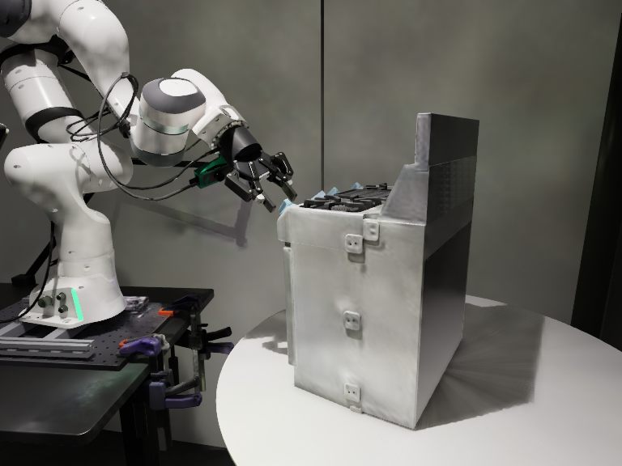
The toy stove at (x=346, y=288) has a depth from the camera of 67.4 cm.
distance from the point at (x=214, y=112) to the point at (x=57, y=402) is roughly 57.8 cm
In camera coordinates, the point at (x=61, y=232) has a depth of 83.7 cm.
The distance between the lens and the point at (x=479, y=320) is 106.5 cm.
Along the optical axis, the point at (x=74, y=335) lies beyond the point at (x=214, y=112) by 16.5 cm.
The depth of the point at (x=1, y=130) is 31.4 cm.
